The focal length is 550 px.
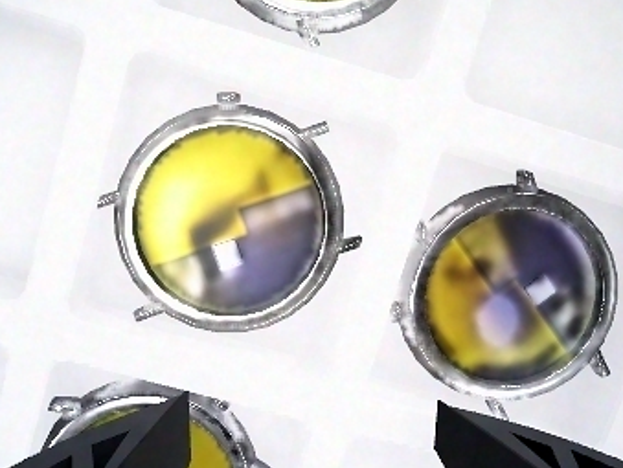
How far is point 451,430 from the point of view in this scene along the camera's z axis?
4.03 inches

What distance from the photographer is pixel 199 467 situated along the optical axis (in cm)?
13.5

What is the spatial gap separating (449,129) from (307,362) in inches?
2.63

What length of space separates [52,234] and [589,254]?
0.129 metres

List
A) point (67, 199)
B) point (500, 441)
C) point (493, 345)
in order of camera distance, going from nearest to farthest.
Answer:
point (500, 441), point (67, 199), point (493, 345)

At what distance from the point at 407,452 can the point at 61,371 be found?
93 mm

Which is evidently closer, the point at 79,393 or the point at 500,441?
the point at 500,441

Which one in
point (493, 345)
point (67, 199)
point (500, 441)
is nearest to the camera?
point (500, 441)

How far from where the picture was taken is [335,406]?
13.0 centimetres

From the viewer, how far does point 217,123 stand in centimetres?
12.7

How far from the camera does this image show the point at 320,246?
0.435 feet

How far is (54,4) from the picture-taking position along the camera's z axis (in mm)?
118

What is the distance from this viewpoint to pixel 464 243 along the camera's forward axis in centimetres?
13.8

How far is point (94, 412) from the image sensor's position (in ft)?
0.421

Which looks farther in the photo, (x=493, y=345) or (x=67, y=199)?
(x=493, y=345)

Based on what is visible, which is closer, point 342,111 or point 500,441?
point 500,441

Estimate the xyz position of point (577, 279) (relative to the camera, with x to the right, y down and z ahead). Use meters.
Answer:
(0.068, 0.012, 0.142)

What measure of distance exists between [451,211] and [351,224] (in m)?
0.025

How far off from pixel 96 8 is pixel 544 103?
4.23 inches

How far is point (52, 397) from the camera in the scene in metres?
0.131

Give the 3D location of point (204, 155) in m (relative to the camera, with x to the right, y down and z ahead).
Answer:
(-0.025, -0.019, 0.130)

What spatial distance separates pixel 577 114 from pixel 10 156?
142 millimetres

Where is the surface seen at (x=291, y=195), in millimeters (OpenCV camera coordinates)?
(-5, -9, 133)
